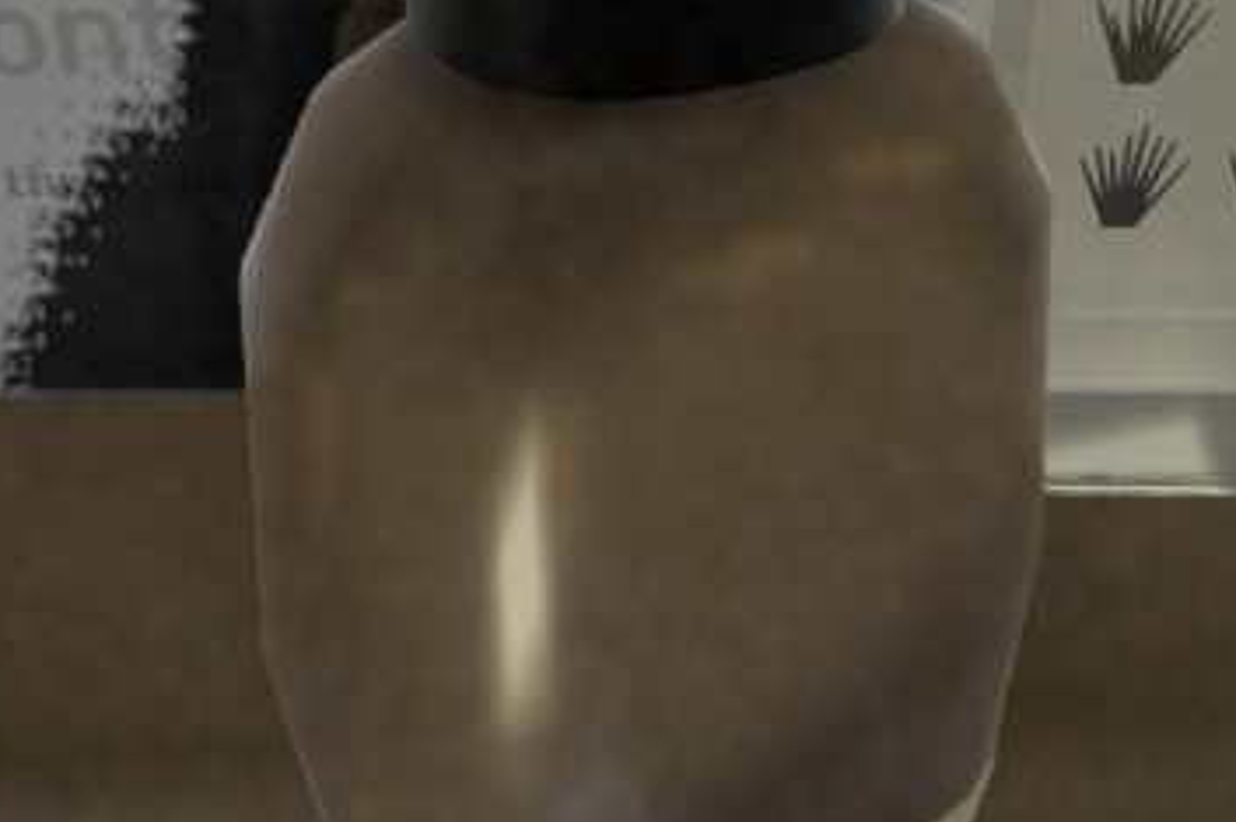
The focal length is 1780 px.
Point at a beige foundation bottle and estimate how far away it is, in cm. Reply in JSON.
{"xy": [537, 557], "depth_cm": 9.5}
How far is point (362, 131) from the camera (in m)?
0.09
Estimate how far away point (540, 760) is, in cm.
10.1
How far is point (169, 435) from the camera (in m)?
0.15
